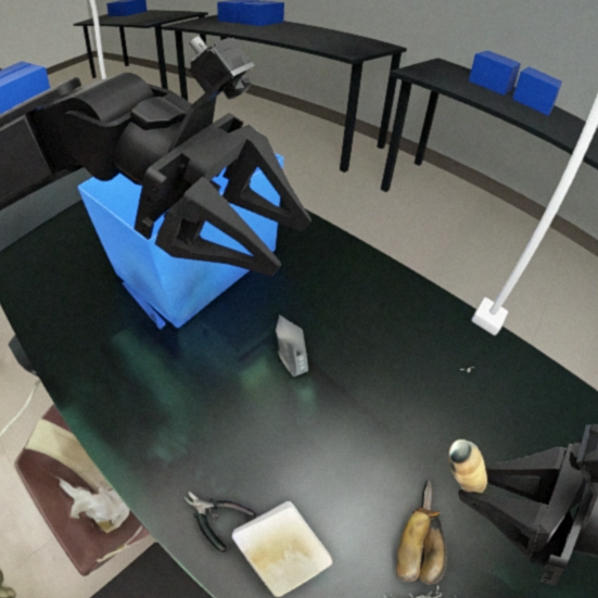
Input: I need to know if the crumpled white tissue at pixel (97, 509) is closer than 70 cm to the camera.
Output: Yep
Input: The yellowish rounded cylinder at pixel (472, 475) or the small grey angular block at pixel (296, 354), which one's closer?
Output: The yellowish rounded cylinder
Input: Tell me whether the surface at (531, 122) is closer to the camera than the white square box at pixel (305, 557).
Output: Nope
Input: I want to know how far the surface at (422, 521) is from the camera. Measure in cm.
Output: 38.0 cm
